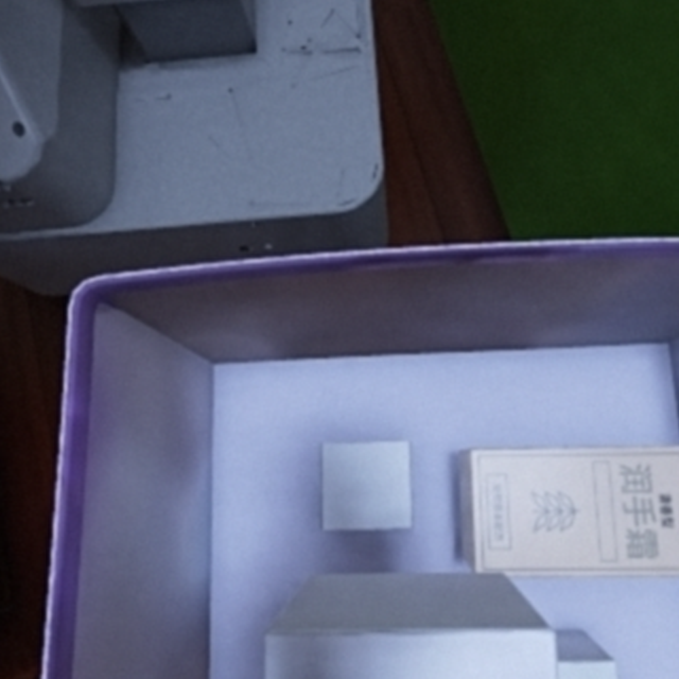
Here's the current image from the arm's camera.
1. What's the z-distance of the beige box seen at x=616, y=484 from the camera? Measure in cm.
22.1 cm
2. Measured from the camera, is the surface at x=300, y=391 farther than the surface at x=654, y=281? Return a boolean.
true
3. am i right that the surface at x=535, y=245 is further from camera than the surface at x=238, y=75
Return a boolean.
false
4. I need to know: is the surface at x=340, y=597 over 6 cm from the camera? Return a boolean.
true
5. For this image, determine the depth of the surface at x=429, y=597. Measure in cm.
9.2 cm
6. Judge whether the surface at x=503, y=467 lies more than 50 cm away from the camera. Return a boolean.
false
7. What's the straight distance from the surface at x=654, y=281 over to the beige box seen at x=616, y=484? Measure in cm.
8.3 cm
